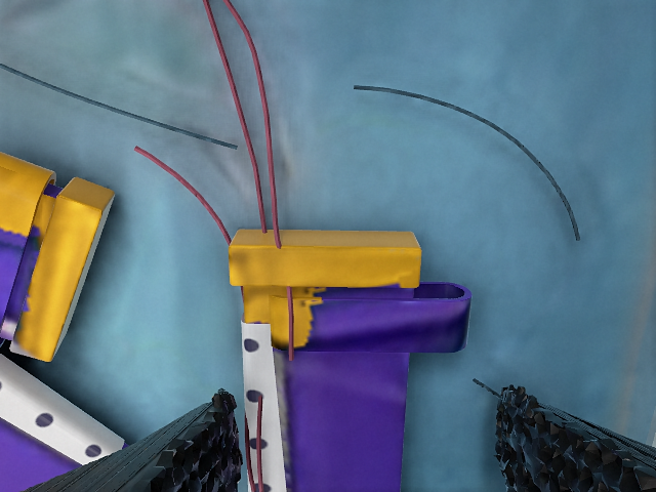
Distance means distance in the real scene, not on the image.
**Work out how far the spot at (254, 355) is from the spot at (335, 3). No need to be exact. Don't use digits.**
Seven centimetres.

**does the spot at (147, 388) sit closer to the lens than the spot at (149, 22) does**
No.

**Checking: how far is the spot at (254, 355) from my camera right now? No need to be exact. Don't use digits.**
Eleven centimetres.

**How far apart are the spot at (229, 171) and the spot at (149, 22) in real space, point to point? No need to be exact. Don't use digits.**
Three centimetres.

**Distance of the spot at (27, 479) relative to the spot at (403, 417)? No need to be exact. Don't use digits.**
Eight centimetres.

